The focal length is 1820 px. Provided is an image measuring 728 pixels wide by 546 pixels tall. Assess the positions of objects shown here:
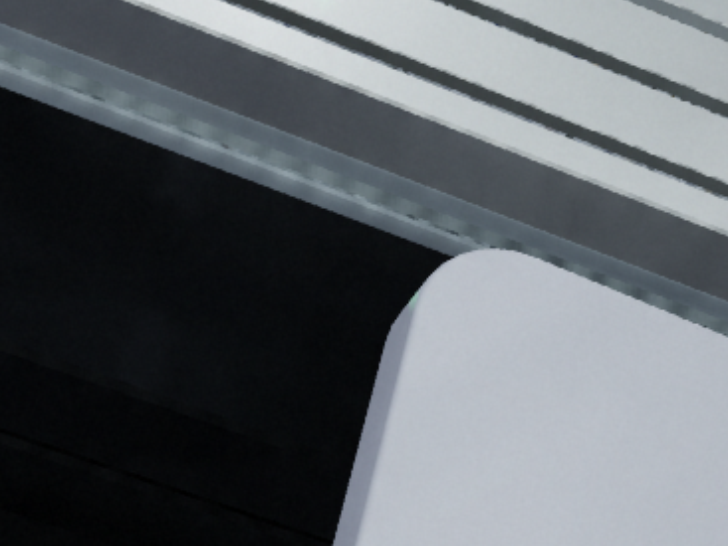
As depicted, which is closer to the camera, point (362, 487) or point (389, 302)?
point (362, 487)

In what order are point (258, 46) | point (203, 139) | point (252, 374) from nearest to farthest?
point (258, 46) → point (203, 139) → point (252, 374)

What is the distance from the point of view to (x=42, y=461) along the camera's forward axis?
990mm

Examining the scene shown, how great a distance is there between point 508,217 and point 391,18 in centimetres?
6.9

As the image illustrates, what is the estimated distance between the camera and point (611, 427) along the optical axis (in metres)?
0.488

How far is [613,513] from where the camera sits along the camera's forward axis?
47.5 centimetres

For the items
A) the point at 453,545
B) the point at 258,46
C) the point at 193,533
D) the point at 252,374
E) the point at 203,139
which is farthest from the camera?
the point at 193,533

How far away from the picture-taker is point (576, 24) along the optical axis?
21.53 inches

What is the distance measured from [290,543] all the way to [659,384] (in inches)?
21.33

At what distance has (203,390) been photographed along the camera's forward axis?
36.25 inches

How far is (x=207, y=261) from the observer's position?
95.8 centimetres

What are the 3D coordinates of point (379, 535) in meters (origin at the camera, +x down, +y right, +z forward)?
(0.064, 0.004, 0.449)

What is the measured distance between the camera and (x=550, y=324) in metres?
0.498

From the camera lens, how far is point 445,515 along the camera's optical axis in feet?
1.501

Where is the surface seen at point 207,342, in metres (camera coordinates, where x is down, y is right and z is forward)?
(0.036, -0.080, 0.935)

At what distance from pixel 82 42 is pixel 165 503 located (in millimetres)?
529

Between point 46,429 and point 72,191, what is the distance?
126 mm

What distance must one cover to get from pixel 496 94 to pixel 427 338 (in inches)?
3.30

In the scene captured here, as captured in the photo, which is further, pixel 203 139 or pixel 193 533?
pixel 193 533

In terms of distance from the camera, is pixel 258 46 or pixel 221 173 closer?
pixel 258 46

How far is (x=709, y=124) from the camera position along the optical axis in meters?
0.546

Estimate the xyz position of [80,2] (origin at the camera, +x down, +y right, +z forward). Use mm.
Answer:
(-74, -78, 498)

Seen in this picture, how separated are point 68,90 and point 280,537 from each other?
0.521 meters
